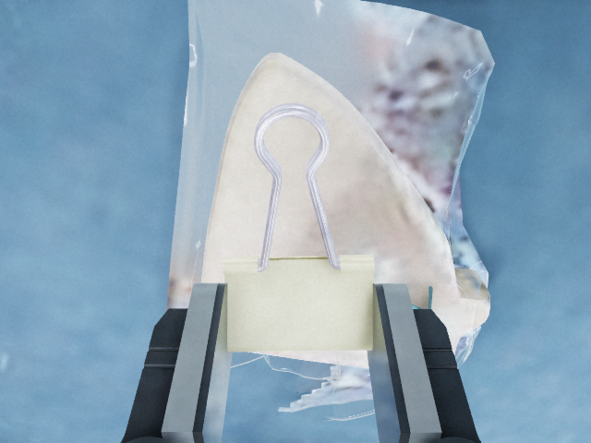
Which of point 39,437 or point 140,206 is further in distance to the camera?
point 39,437

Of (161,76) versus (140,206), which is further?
(140,206)

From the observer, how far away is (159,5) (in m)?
0.159

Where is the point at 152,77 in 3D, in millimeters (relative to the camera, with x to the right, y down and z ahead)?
(-42, -43, 172)

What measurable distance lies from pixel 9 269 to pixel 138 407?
14.2 cm

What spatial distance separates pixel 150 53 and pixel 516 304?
165 millimetres

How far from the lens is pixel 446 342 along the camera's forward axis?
113 mm

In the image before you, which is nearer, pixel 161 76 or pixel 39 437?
pixel 161 76

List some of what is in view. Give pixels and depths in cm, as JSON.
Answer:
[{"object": "yellow binder clip", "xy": [256, 316], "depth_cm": 12.4}]

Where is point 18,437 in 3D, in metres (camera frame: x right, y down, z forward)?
(-0.135, 0.105, 0.284)

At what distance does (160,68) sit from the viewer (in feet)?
0.559

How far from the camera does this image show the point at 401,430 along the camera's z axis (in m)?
0.093

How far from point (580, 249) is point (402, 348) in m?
0.136

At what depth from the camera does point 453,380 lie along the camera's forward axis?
10.6cm

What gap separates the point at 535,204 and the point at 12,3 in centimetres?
17.3

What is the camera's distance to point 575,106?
17.8cm

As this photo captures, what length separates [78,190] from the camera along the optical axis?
19.6cm

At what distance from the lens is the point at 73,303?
22.9 centimetres
